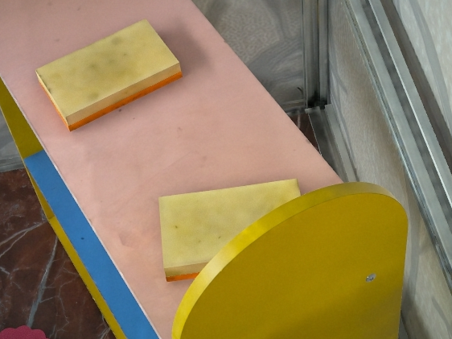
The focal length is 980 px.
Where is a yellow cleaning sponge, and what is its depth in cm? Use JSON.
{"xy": [129, 71], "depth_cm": 89.8}
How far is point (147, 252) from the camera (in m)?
0.805
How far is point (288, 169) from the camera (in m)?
0.842
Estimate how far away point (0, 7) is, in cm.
99.3
